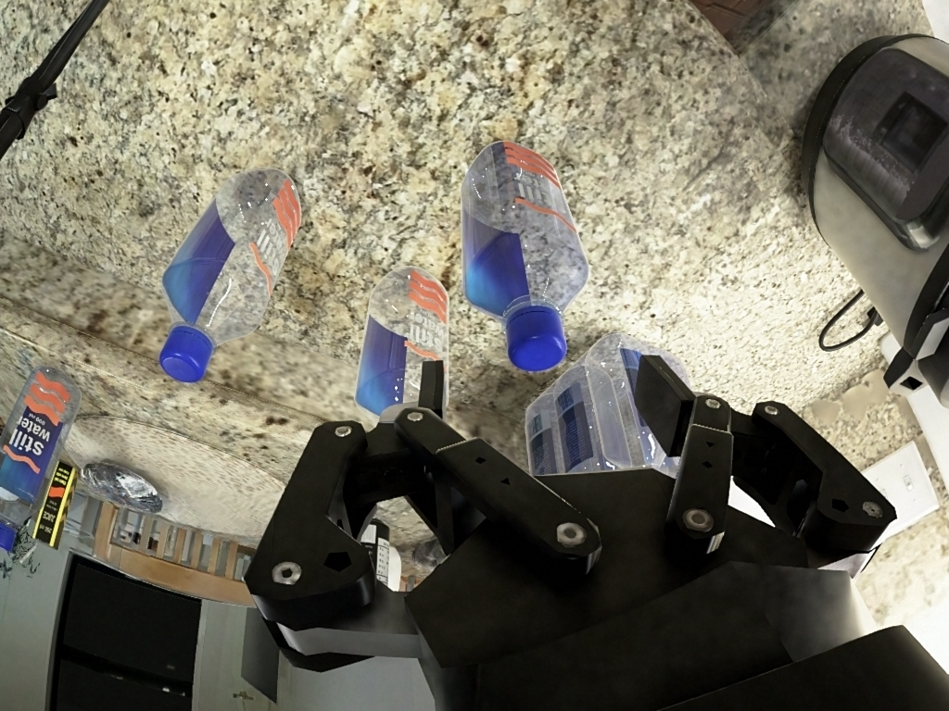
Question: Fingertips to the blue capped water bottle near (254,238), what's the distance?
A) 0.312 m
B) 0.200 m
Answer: B) 0.200 m

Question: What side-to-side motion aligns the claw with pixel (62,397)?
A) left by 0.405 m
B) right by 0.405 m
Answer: A) left by 0.405 m

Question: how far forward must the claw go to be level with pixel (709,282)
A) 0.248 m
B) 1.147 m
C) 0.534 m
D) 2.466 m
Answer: A) 0.248 m

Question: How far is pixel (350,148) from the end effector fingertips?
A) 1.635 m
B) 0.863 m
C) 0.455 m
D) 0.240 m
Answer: D) 0.240 m

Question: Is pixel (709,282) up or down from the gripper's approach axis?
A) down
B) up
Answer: A) down

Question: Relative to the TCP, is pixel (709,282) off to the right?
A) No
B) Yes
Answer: B) Yes

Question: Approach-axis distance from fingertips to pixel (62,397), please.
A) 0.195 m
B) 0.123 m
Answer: B) 0.123 m

